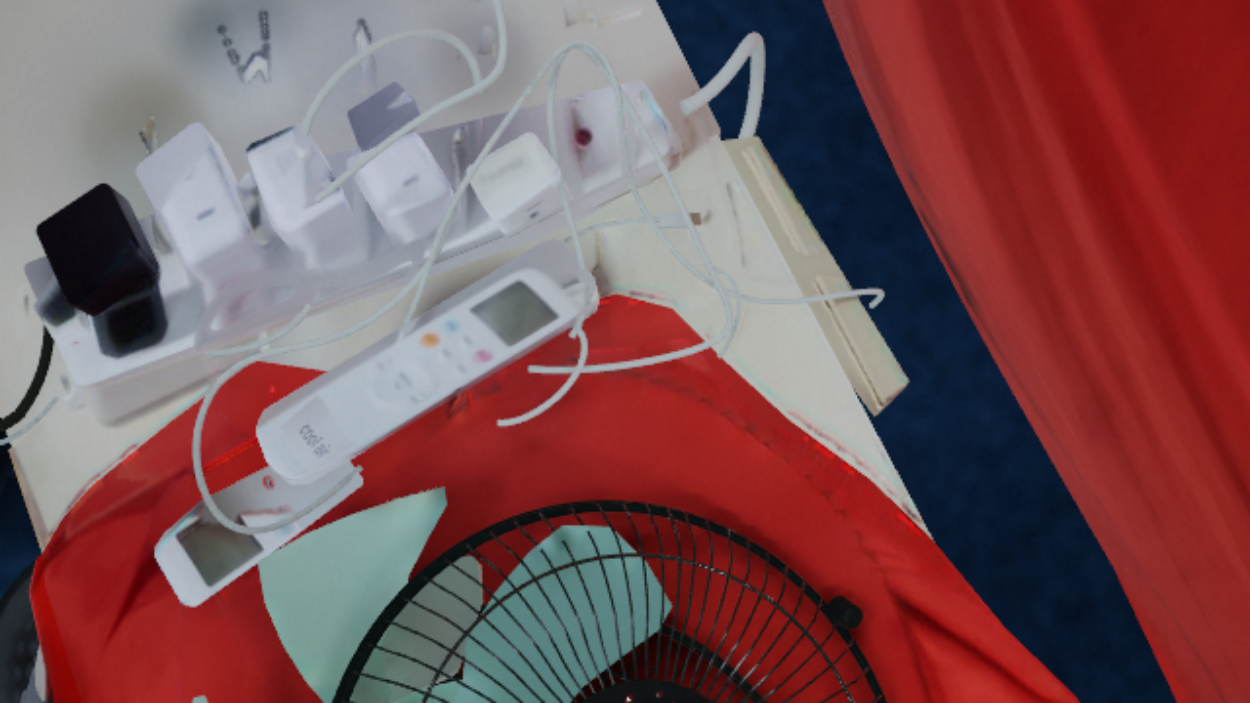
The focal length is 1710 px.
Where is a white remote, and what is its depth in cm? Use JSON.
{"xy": [506, 301], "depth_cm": 80.7}
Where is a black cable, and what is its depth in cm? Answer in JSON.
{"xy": [40, 373], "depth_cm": 83.8}
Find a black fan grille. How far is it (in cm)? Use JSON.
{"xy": [840, 608], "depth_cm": 80.0}
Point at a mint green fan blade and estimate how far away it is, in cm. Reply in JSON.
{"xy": [319, 631], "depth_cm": 74.7}
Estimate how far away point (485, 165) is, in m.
0.788
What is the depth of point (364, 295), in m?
0.843
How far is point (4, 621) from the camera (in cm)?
132.4
